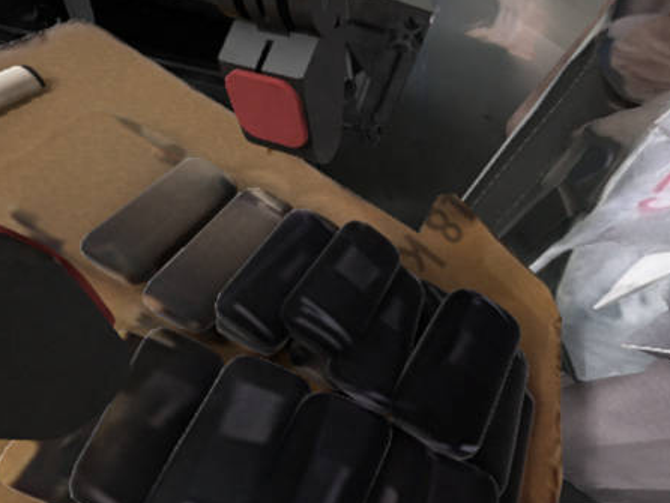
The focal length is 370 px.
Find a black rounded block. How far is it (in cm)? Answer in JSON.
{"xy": [269, 274], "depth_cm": 18.0}
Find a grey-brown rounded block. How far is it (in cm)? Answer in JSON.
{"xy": [164, 222], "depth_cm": 19.7}
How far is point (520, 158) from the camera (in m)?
0.58
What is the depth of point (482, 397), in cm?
17.2
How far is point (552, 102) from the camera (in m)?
0.54
